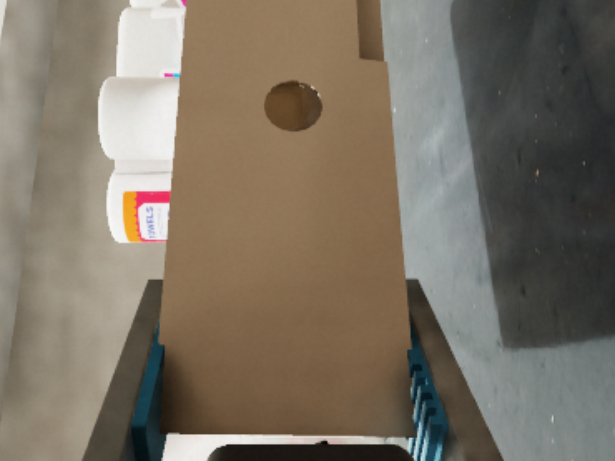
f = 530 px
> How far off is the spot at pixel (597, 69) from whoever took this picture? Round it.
The depth is 26 cm.
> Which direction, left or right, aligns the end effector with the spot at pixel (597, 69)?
I'd say right.
